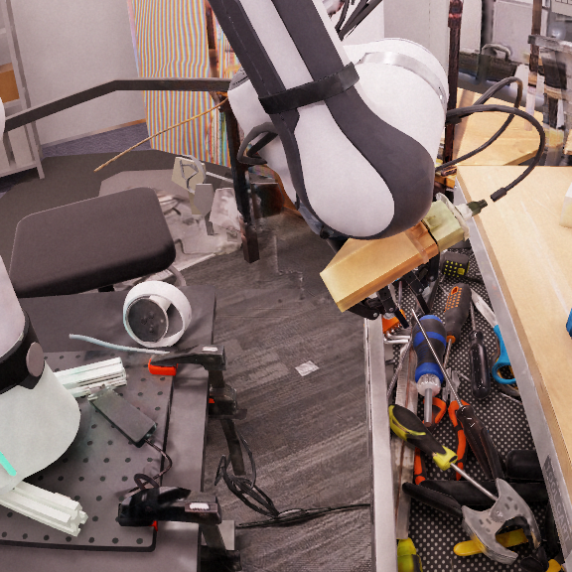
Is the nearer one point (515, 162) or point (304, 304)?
point (515, 162)

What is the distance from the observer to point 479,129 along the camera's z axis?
1381 mm

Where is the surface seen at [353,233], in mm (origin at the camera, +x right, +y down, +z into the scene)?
(46, -36, 375)

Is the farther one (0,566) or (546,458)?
(0,566)

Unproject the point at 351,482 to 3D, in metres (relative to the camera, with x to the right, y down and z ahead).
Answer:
(0.166, 0.514, 1.376)

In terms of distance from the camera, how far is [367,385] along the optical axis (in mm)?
573

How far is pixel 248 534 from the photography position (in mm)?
1270

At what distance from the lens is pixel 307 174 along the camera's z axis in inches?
14.00

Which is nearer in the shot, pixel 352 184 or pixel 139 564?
pixel 352 184

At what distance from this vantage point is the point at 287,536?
1.26 m

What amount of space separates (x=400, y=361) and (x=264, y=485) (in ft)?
2.91

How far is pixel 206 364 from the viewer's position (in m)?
0.68

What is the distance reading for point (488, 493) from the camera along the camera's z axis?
1.524 feet

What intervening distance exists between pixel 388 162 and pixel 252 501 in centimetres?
121.0

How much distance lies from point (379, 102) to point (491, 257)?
359 millimetres

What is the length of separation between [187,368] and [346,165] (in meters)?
0.45

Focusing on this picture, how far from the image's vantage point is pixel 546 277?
0.57 m

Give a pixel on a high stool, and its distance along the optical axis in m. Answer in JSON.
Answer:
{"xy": [46, 240], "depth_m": 1.462}
